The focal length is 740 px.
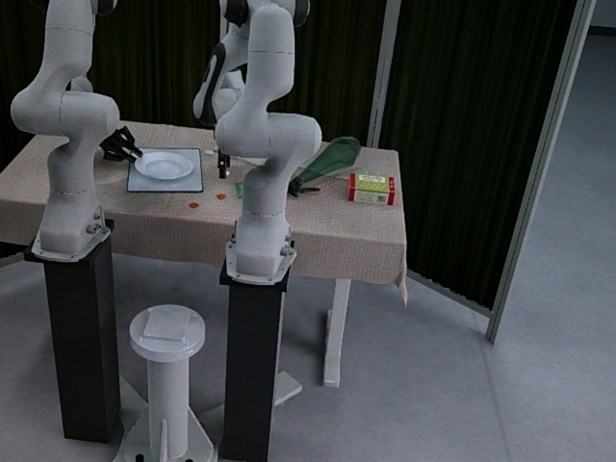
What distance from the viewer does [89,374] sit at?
215.4 cm

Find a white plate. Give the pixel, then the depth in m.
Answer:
(165, 168), 2.335 m

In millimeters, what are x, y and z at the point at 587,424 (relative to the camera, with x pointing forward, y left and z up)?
(2570, -959, -665)

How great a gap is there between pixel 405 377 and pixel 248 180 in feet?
3.90

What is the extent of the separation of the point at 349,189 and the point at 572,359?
4.052ft

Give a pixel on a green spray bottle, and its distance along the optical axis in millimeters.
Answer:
(335, 158), 2373 millimeters

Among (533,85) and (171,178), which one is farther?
(533,85)

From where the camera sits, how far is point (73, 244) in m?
1.85

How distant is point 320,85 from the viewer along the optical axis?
109.94 inches

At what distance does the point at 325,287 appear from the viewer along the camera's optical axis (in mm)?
3117

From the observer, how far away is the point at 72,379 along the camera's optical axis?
2.17m

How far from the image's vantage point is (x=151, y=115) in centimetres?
282.7

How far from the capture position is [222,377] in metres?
2.60

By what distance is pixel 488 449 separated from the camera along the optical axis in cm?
243.4

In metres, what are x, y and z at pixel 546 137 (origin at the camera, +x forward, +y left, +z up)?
(2.455, -0.781, 0.308)

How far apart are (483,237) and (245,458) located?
118.4 centimetres

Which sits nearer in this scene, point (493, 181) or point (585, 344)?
point (493, 181)

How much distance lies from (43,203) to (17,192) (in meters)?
0.10

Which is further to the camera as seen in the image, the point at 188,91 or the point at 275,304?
the point at 188,91
